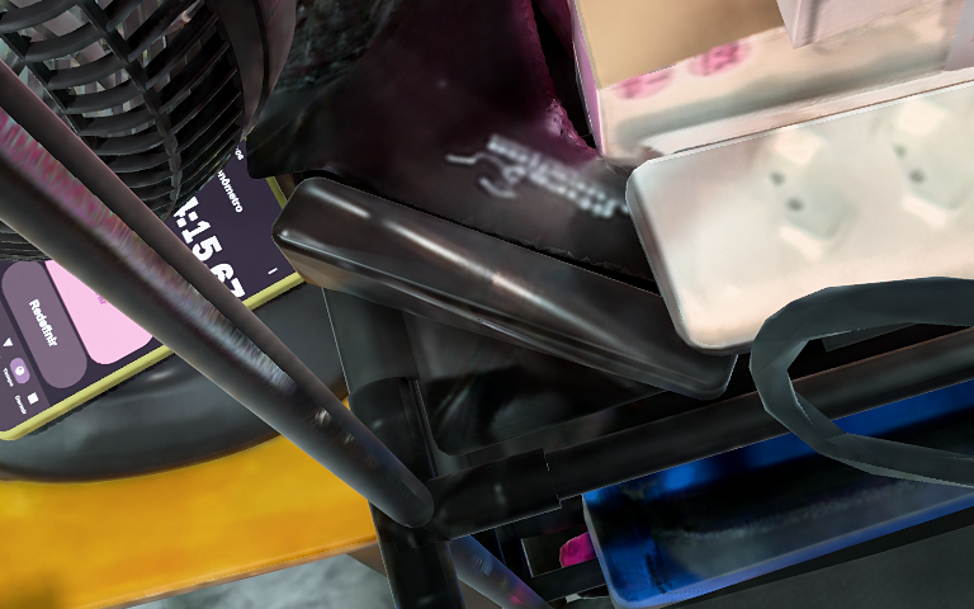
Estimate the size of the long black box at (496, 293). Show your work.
True size ≈ 14.4 cm
Edges: (277, 216), (730, 375)
Apparent size = sqrt((730 - 277)^2 + (375 - 216)^2) = 480 px
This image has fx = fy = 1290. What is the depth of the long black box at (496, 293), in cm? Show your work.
Distance = focal length * true size / apparent size = 1290 * 14.4 / 480 = 38.7 cm
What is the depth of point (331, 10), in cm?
44.1
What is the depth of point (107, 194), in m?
0.16
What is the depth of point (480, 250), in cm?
38.9
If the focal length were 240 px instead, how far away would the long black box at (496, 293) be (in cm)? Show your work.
Distance = focal length * true size / apparent size = 240 * 14.4 / 480 = 7.2 cm
